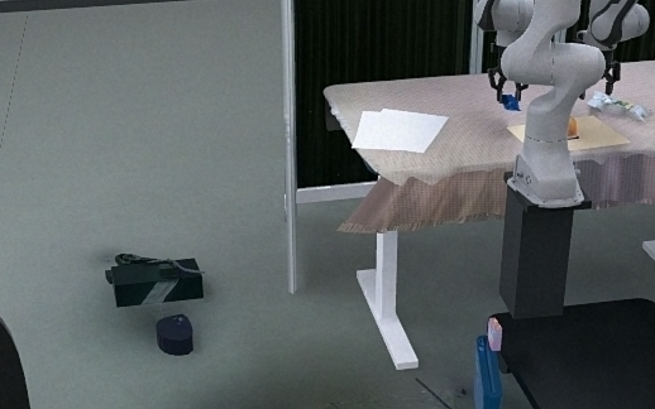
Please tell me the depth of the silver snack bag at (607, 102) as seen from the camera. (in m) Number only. 3.32
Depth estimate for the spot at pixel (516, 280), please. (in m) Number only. 2.91
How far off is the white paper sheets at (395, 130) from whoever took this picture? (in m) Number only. 3.21
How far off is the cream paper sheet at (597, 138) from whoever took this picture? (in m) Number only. 3.15
